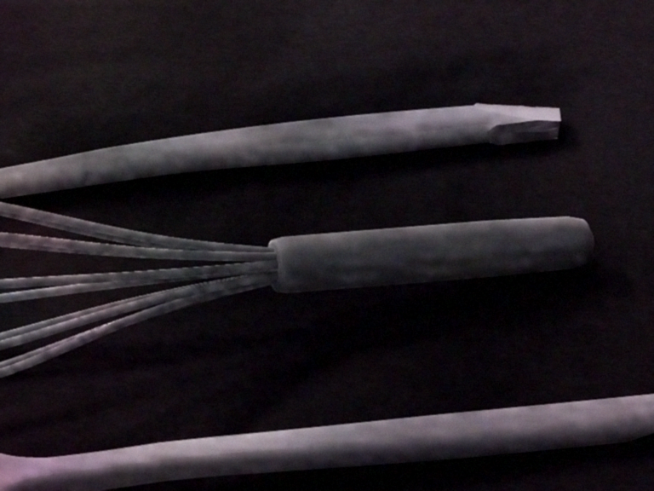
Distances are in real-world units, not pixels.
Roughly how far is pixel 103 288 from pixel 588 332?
11.0cm

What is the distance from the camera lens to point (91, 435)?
0.50m

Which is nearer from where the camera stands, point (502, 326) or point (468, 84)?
point (502, 326)

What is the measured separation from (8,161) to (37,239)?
0.11 meters

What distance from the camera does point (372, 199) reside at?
59.3cm

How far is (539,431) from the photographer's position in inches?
19.45

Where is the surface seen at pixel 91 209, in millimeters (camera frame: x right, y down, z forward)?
(-59, -9, 589)

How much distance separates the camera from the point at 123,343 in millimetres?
535

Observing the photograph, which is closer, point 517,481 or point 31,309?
point 517,481

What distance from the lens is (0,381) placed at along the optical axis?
1.712 ft

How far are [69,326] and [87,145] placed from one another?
11.7 centimetres

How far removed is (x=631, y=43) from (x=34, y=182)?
0.605ft

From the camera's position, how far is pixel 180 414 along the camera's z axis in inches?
20.08

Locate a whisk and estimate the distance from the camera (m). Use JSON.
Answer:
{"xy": [312, 274], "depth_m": 0.535}

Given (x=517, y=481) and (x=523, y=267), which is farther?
(x=523, y=267)

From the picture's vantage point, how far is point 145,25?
0.68 metres

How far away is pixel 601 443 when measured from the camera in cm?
49.8

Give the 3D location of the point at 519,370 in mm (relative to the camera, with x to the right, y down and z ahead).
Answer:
(43, 28, 525)
